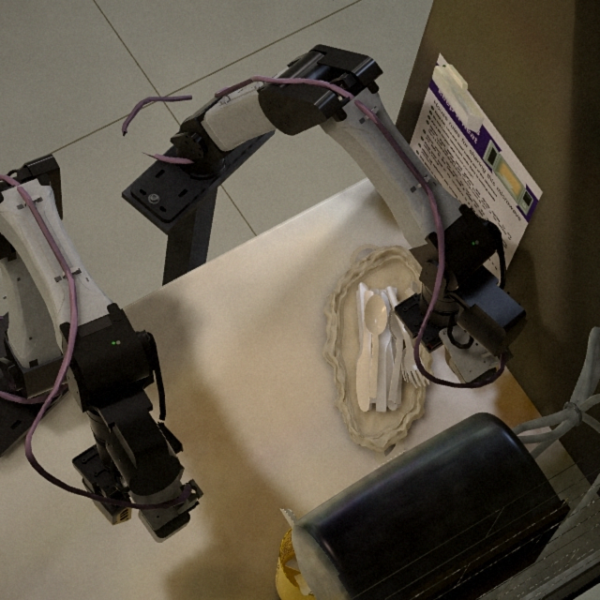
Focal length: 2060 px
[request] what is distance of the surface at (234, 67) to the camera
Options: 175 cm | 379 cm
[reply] 379 cm
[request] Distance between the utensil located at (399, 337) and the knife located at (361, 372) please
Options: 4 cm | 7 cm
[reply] 7 cm
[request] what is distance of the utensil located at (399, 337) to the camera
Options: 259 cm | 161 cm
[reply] 259 cm
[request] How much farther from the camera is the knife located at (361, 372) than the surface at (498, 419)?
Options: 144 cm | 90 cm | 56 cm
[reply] 56 cm
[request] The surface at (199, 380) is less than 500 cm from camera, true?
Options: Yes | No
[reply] Yes
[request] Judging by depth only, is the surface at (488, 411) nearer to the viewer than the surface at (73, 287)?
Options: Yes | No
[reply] No
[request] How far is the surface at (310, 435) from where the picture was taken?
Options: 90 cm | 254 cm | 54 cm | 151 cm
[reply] 254 cm
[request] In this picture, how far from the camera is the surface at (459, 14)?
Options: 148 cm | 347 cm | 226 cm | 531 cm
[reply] 226 cm
